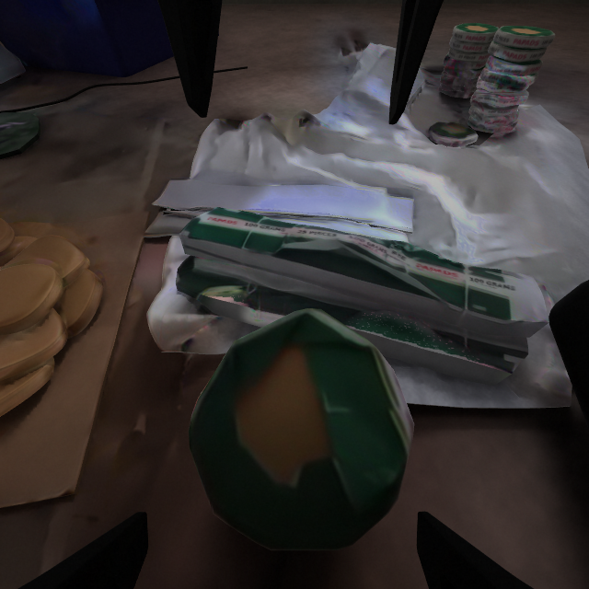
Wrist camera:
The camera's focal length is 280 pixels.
Along where the gripper points, the separation between its tips and point column 524, row 394 is 16.1 cm.
The side offset from the fingertips to point column 330, row 421 works out to 2.0 cm to the right.
Moving straight along its axis, the tool tip reaches the level of the round green packet located at column 340, row 423 after 2.9 cm.
The off-center distance of the round green packet located at column 340, row 423 from the gripper centerline is 2.4 cm to the right.
To face point column 330, row 421 head-on, the arm should shift in its camera frame up.
In the pointing direction, the distance still to close between the jaws and point column 330, row 421 is 3.0 cm.
The lateral move that lines the hand up with point column 524, row 394 is 21.5 cm to the right.
